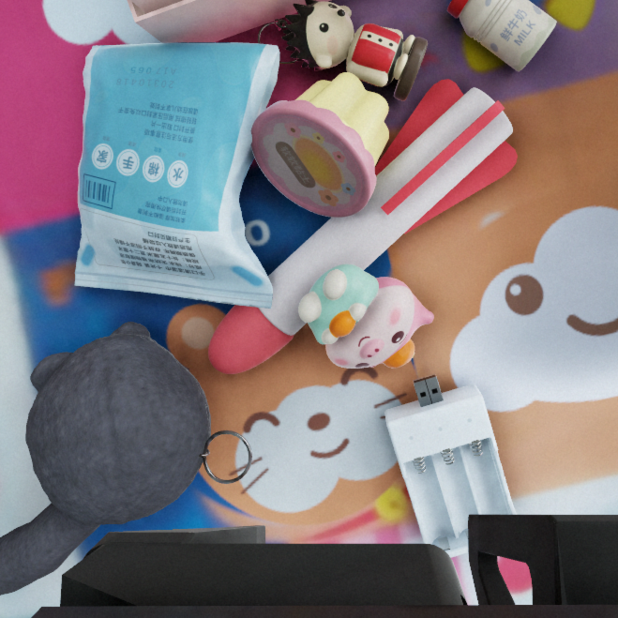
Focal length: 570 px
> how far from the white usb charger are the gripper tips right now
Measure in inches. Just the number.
3.9
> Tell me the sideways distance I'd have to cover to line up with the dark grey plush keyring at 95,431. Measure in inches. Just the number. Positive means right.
-4.2
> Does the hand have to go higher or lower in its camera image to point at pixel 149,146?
up
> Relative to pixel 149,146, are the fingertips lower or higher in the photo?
lower
